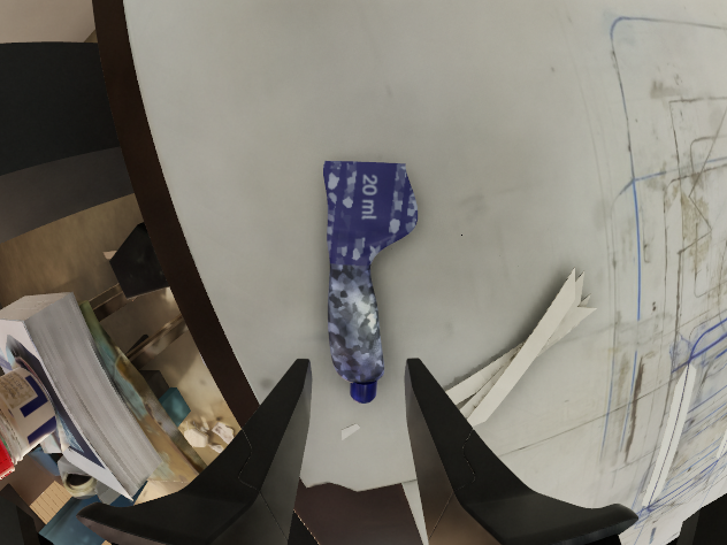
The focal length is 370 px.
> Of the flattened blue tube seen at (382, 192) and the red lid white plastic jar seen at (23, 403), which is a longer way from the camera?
the red lid white plastic jar
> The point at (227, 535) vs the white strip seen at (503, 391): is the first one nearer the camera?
yes
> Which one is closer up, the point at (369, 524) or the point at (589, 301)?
the point at (589, 301)
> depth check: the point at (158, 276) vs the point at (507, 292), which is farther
the point at (158, 276)
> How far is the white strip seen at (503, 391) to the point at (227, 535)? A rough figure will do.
0.13 meters
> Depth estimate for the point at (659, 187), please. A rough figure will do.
0.13 meters
